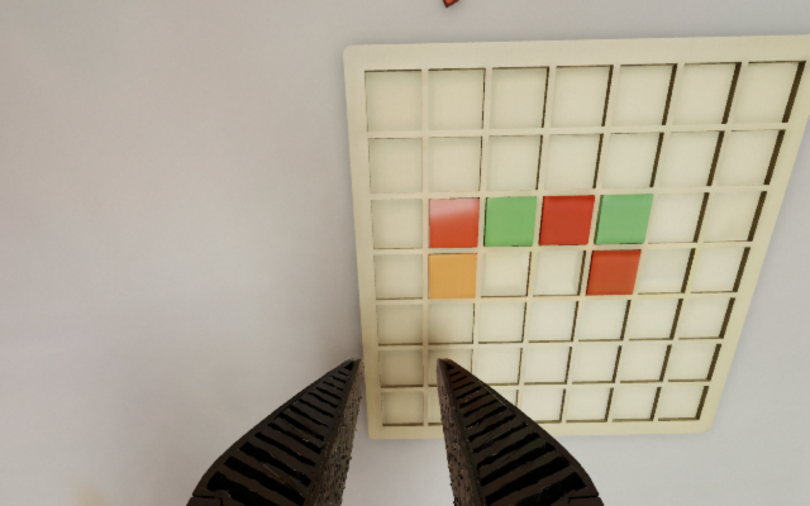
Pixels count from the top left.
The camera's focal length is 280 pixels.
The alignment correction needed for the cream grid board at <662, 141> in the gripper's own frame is thirteen centimetres right and eight centimetres up.
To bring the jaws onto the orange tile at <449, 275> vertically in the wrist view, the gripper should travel one centimetre up.
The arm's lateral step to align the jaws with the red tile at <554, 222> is eight centimetres right.
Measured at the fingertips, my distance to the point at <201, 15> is eighteen centimetres.
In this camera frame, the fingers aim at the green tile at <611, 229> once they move up.
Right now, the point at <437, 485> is fifteen centimetres from the gripper tips.
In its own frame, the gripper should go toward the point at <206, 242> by eleven centimetres left and three centimetres up.
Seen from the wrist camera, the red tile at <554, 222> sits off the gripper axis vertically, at four centimetres up.
